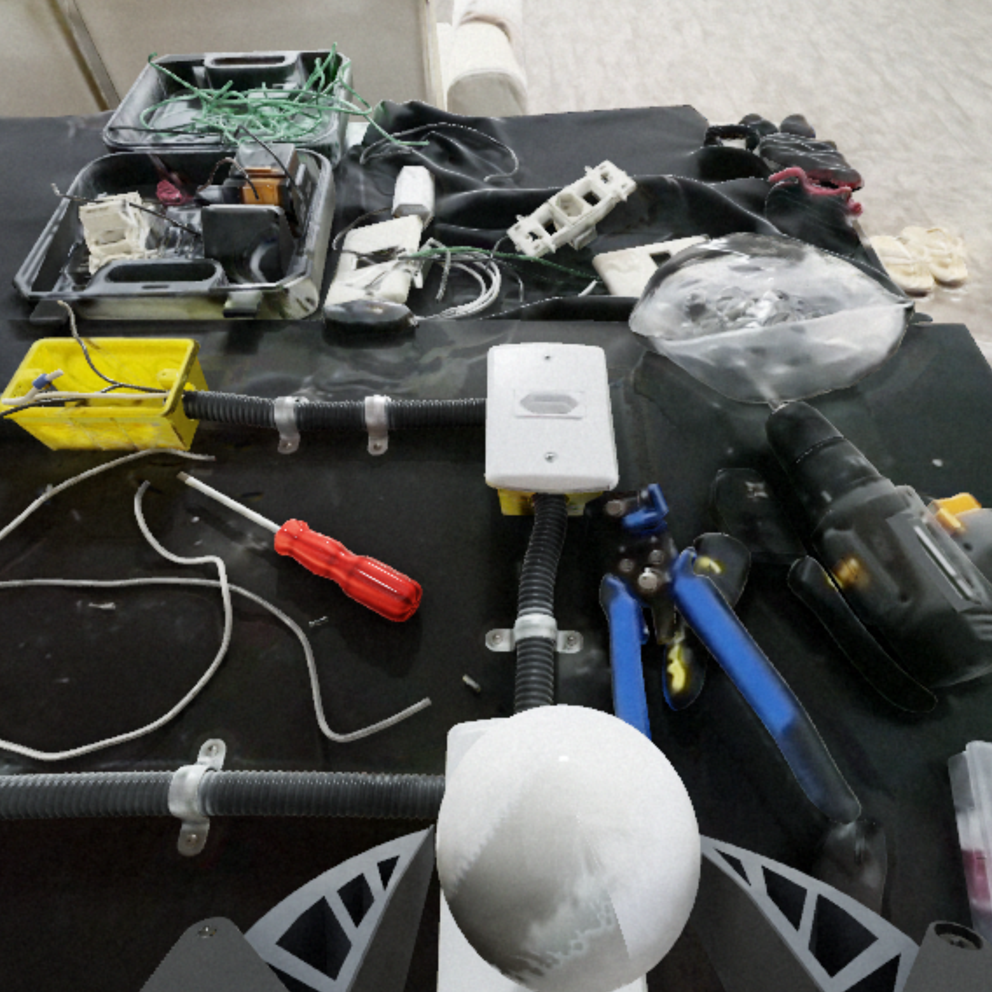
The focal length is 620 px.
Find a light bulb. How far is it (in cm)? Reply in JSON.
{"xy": [603, 875], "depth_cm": 11.4}
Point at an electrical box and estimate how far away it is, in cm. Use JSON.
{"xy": [556, 404], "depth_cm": 38.5}
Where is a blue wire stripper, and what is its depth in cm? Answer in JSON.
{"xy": [617, 537], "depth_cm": 35.9}
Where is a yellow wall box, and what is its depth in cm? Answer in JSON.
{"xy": [82, 374], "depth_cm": 43.5}
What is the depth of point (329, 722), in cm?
32.3
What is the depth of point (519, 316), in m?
0.50
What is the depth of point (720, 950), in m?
0.12
